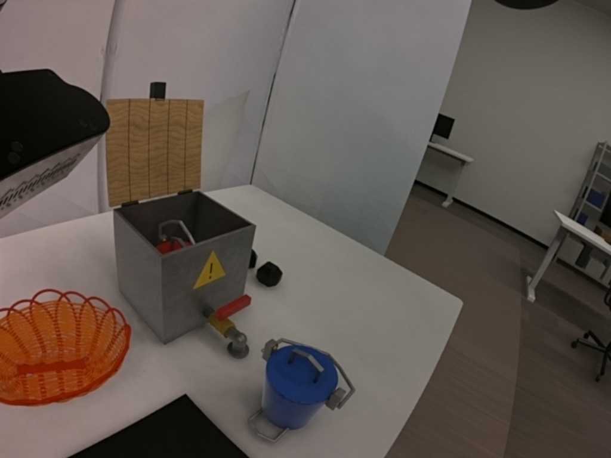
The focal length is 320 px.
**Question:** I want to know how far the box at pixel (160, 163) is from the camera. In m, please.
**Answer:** The range from the camera to the box at pixel (160, 163) is 0.349 meters.

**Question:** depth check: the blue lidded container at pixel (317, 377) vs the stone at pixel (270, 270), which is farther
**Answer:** Of the blue lidded container at pixel (317, 377) and the stone at pixel (270, 270), the more distant from the viewpoint is the stone.

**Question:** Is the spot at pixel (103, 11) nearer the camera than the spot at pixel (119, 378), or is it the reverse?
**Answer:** Looking at the spot at pixel (103, 11) and the spot at pixel (119, 378), what sits nearer the lens is the spot at pixel (119, 378).

